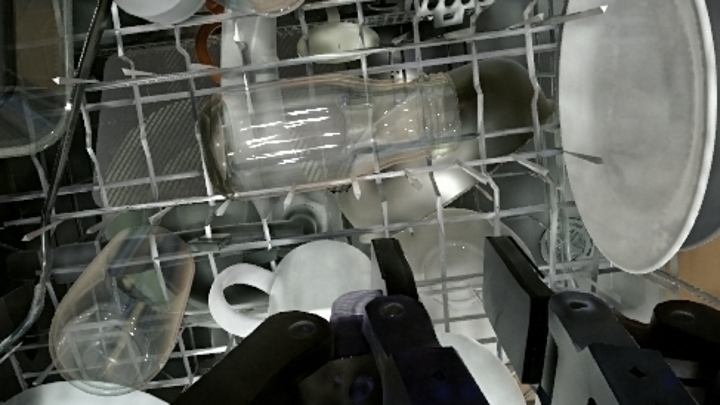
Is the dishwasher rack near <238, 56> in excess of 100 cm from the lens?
no
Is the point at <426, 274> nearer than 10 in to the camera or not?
no
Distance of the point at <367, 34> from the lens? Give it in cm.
61.0 cm
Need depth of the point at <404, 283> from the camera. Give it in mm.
142 mm
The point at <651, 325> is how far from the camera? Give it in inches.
5.0 in
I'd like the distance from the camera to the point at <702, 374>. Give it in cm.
12.1 cm
